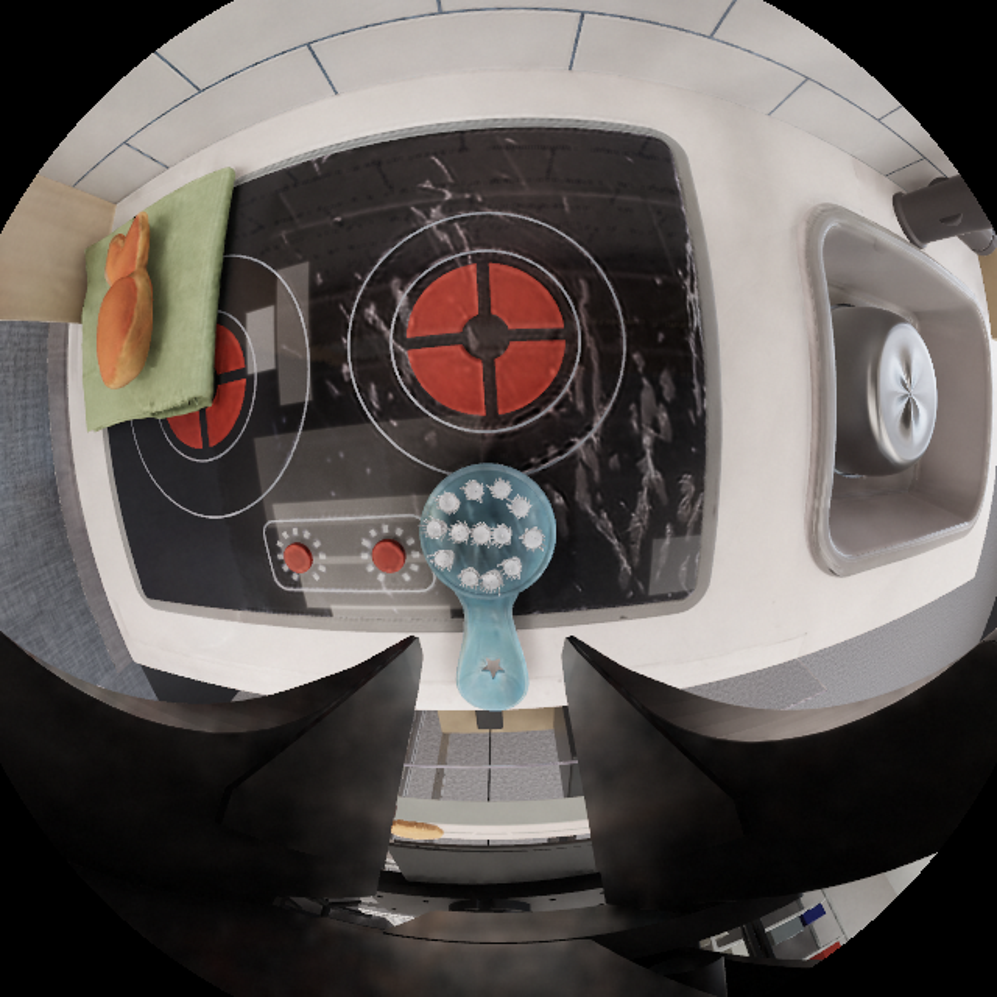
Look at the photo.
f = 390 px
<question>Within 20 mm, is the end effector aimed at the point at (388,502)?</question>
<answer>No.</answer>
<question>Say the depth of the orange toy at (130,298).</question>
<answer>86 mm.</answer>
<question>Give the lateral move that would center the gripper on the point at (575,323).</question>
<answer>Right: 27 mm.</answer>
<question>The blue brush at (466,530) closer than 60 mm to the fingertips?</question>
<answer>Yes.</answer>
